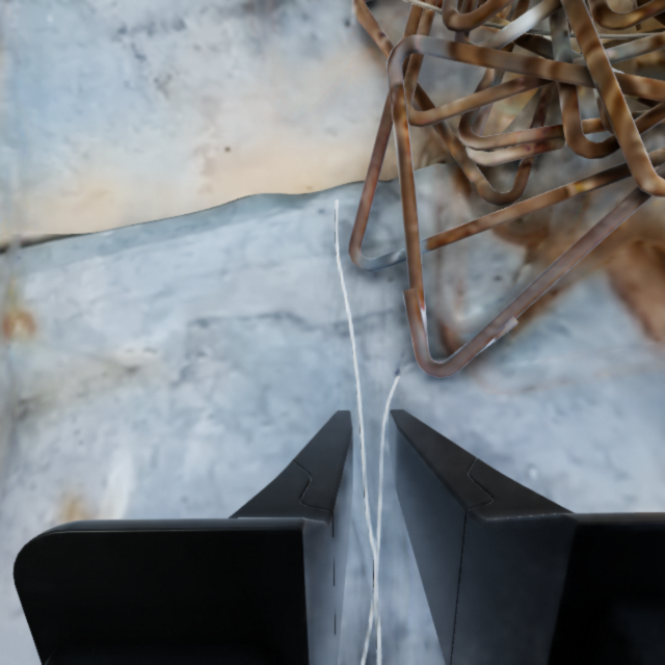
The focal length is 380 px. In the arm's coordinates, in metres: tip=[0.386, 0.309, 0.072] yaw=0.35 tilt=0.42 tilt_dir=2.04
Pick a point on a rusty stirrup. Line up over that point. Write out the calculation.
Rusty stirrup: at (531, 83)
Where the gripper would land: (366, 415)
Gap right in the picture ~ 0.061 m
Gap up in the picture ~ 0.116 m
Picture right, in the arm's axes = (cos(yaw), sin(yaw)) = (cos(0.35), sin(0.35)) = (0.939, 0.343)
Picture up, in the arm's axes = (-sin(yaw), cos(yaw)) = (-0.343, 0.939)
Move = gap right * picture right + gap up * picture up = 0.061 * (0.939, 0.343) + 0.116 * (-0.343, 0.939) = (0.017, 0.130) m
Goal = tip + move = (0.386, 0.309) + (0.017, 0.130) = (0.403, 0.439) m
Length of the move = sqrt(0.017**2 + 0.130**2) = 0.131 m
Lined up before moving (within 0.02 m)? 0.131 >= 0.02, so no
